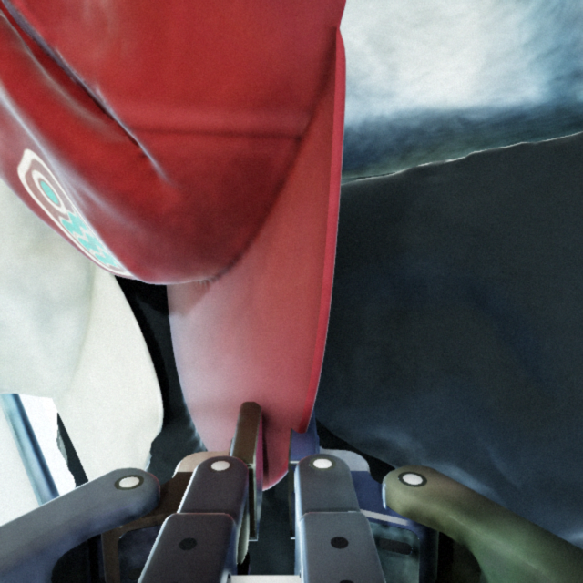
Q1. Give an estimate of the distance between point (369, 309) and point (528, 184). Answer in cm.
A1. 5.7

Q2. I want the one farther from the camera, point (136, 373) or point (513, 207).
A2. point (136, 373)

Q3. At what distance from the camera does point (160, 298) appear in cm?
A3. 27.8

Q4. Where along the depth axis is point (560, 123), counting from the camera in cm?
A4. 11.9

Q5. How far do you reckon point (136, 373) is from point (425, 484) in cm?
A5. 17.8

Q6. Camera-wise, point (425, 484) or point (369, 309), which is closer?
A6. point (425, 484)

